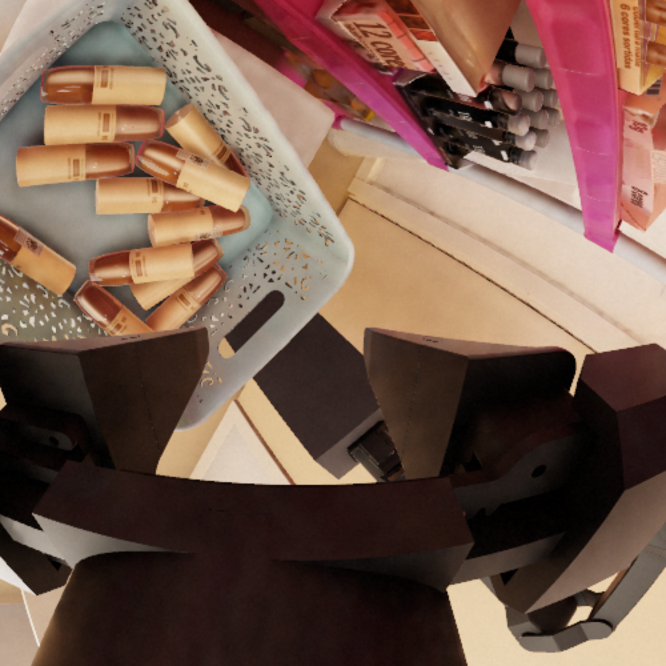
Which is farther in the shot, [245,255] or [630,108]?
[245,255]

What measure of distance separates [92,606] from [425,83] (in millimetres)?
515

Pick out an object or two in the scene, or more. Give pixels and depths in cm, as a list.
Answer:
- orange display tray (621, 7): 9.2 cm
- small box (373, 25): 27.2 cm

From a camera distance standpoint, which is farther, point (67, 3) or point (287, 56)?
point (287, 56)

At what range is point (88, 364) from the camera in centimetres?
6.3

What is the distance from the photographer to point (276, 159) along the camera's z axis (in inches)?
8.41

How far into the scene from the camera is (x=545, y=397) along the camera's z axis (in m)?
0.068

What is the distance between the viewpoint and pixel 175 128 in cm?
21.6

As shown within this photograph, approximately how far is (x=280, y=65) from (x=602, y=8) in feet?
2.104

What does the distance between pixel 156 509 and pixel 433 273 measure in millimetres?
909

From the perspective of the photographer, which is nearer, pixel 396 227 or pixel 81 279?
pixel 81 279

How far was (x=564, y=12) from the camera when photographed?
10.9cm

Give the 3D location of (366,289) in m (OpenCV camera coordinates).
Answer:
(0.093, -0.117, 1.011)

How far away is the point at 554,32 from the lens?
12.5cm

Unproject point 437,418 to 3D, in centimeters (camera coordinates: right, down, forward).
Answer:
(2.3, 1.9, 7.9)

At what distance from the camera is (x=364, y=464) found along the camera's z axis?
48.7 cm

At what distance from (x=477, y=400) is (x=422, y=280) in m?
0.870

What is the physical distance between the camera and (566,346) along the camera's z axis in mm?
676
